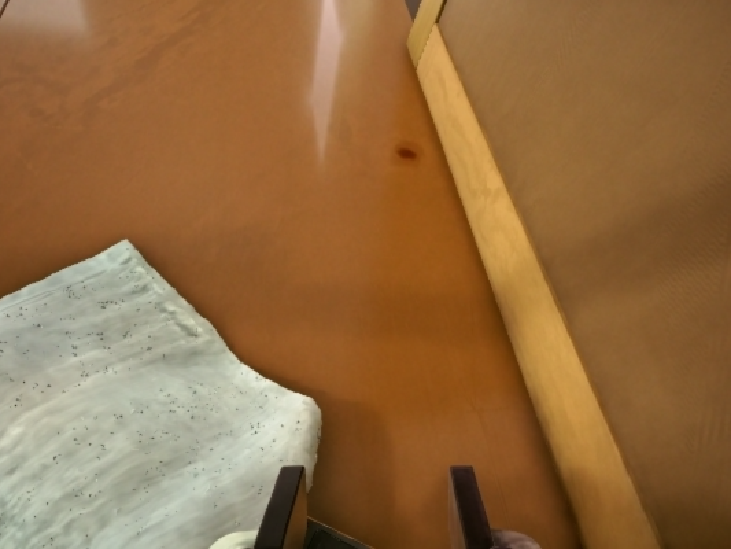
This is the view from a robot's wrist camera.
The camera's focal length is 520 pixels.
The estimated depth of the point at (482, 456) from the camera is 236mm.
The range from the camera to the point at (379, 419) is 238mm.
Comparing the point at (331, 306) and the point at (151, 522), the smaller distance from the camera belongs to the point at (151, 522).
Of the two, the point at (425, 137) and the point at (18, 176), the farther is the point at (425, 137).
